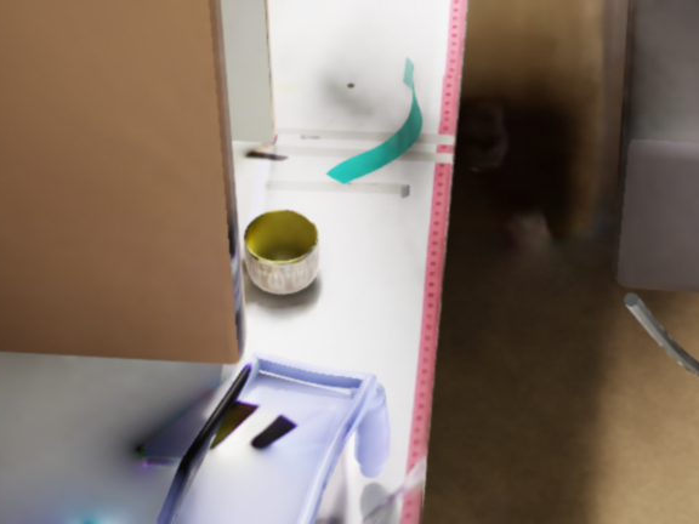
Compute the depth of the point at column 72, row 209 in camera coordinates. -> 5.0 feet
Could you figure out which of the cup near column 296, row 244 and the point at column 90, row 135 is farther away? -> the cup near column 296, row 244
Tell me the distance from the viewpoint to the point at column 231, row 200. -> 5.0 feet
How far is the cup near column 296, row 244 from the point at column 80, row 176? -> 0.8 feet
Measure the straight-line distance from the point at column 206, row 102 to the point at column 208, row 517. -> 0.8 feet
